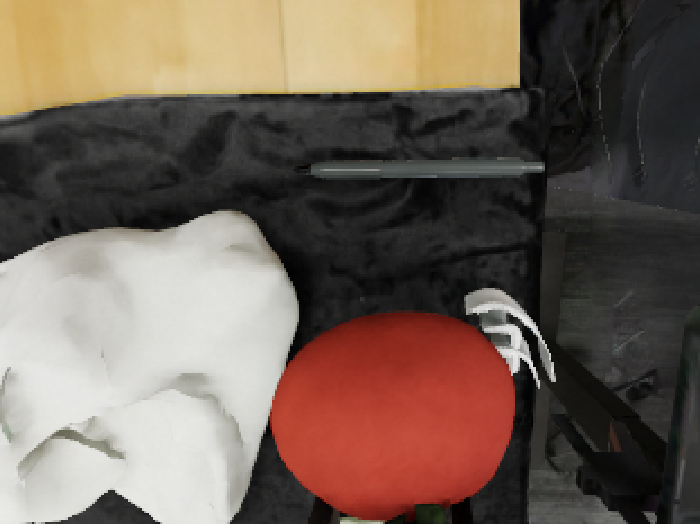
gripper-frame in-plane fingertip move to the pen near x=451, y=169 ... right: 2.9 cm, up: 13.0 cm
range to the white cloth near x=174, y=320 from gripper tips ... 13.7 cm
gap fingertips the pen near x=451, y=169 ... 16.7 cm
